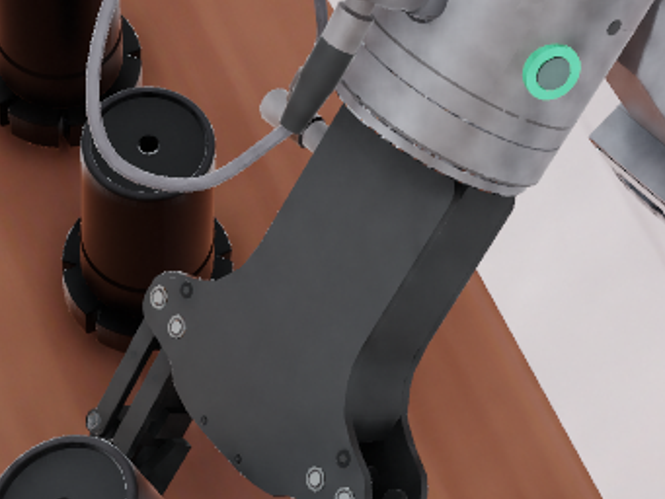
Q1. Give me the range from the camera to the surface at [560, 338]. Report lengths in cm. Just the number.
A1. 155.7

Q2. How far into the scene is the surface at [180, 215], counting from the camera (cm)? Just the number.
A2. 62.5

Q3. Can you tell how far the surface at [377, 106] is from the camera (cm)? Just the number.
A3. 46.8

